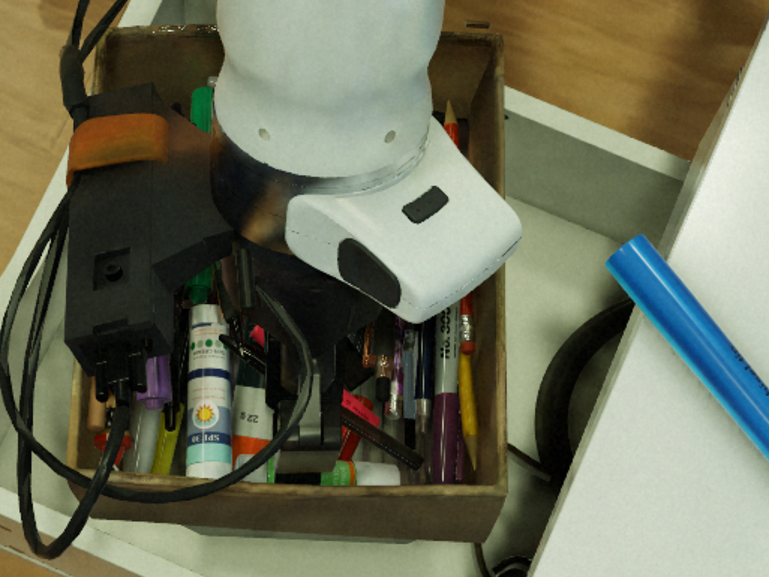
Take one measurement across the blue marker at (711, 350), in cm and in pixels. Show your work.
True span ≈ 1.8 cm
Edge pixels: (690, 368), (728, 337)
Apparent span = √((728 − 690)² + (368 − 337)²) = 49 px
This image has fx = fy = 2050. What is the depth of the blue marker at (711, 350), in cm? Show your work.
Distance = focal length × true span / apparent span = 2050 × 1.8 / 49 = 75.3 cm
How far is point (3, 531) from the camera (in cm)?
108.0
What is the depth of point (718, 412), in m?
0.77
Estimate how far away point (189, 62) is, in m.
1.04
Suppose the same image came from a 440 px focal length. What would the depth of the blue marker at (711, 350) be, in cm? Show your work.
Distance = focal length × true span / apparent span = 440 × 1.8 / 49 = 16.2 cm
